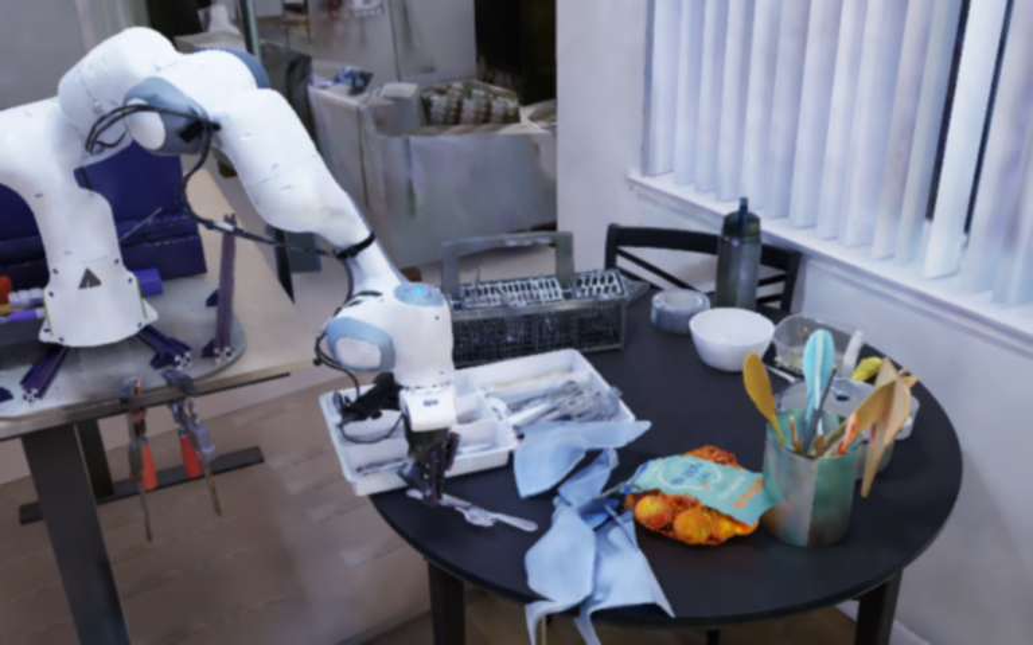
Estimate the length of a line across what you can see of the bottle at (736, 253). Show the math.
Physical size ≈ 8.2 cm
Edge pixels: (718, 252), (759, 255)
Size in pixels = sqrt((759 - 718)^2 + (255 - 252)^2) = 41 px
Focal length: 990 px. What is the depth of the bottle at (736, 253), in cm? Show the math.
Depth = focal length * physical size / size in pixels = 990 * 8.2 / 41 = 198.0 cm
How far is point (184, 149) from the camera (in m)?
1.29
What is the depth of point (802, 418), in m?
1.49
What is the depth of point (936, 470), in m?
1.61
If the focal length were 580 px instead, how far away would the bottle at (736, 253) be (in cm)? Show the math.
Depth = focal length * physical size / size in pixels = 580 * 8.2 / 41 = 116.0 cm
